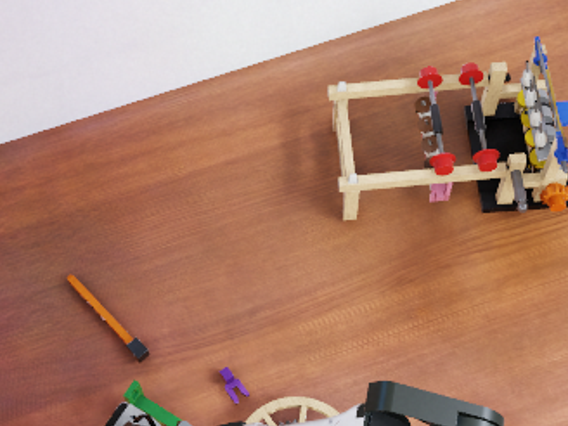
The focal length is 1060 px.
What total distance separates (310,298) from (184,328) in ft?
0.57

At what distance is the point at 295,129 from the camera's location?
1.55 metres

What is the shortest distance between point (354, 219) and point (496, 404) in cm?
31.3

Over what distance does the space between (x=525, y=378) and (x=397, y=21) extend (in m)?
0.59

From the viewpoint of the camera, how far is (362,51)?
1.61 meters

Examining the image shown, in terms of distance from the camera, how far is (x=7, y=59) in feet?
4.59

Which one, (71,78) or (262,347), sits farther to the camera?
(71,78)

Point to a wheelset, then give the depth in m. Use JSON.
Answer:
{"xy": [428, 82], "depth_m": 1.444}

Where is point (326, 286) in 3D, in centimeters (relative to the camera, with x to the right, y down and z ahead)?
(5.7, 9.9, 142.3)

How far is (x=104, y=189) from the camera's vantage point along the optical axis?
4.924 ft

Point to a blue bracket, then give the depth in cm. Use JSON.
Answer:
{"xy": [563, 115], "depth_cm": 140.4}

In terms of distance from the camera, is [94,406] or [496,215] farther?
[496,215]

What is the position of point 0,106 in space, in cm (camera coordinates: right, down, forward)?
(-39.5, -14.9, 147.1)

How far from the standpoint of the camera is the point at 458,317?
1399 mm

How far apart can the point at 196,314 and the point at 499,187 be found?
0.44 m

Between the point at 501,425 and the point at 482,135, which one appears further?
the point at 482,135

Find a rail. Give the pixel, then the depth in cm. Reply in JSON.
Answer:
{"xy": [364, 180], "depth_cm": 138.6}

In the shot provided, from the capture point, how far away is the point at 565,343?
1.38 m

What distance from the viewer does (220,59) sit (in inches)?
61.67

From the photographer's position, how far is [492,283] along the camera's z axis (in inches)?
56.04
